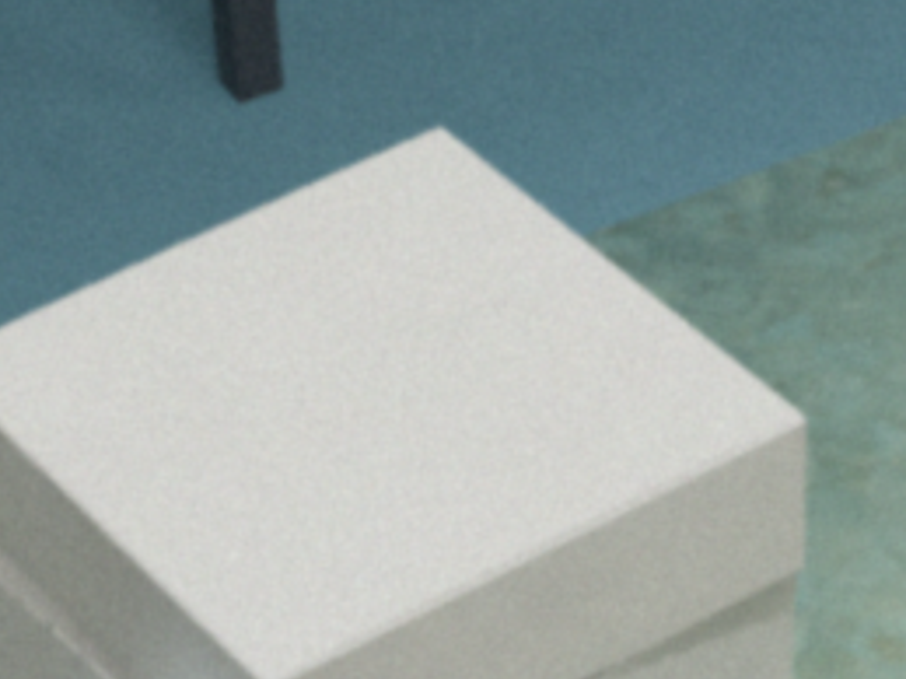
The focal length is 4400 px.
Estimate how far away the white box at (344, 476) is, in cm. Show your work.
Physical size: about 17.7 cm
Opposite edges: (70, 617), (671, 309)
Size in the image = sqrt((671 - 70)^2 + (617 - 309)^2) = 675 px
Distance from the camera = focal length * physical size / size in the image = 4400 * 17.7 / 675 = 115.4 cm
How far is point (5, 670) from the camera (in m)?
1.212
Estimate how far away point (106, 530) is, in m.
1.115
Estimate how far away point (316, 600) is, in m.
1.087
